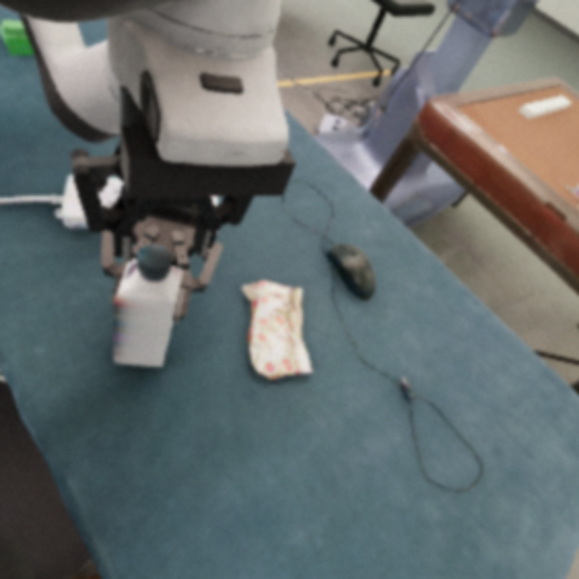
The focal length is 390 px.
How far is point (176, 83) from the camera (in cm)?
18.0
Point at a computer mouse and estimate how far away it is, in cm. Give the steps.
Position in the image: (343, 260)
Edge pixels: (338, 243), (372, 296)
Size in pixels = sqrt((372 - 338)^2 + (296 - 243)^2) = 63 px
Actual size: about 11.3 cm
Distance = focal length * actual size / size in pixels = 390 * 11.3 / 63 = 70.0 cm
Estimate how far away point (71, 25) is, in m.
0.465
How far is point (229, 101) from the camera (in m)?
0.189
